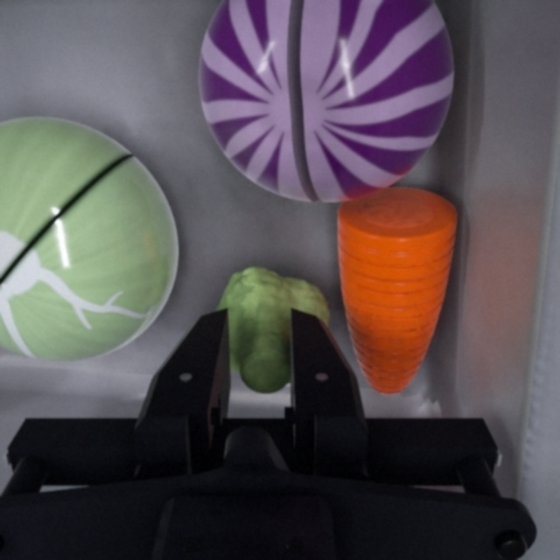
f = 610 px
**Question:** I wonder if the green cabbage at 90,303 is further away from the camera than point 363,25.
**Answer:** Yes.

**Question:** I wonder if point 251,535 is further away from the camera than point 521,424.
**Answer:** No.

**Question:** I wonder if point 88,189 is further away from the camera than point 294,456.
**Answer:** Yes.

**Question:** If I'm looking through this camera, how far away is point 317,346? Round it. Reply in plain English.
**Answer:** Its depth is about 6 inches.

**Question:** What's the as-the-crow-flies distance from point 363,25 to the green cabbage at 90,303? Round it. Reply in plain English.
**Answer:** Estimated: 4 inches.

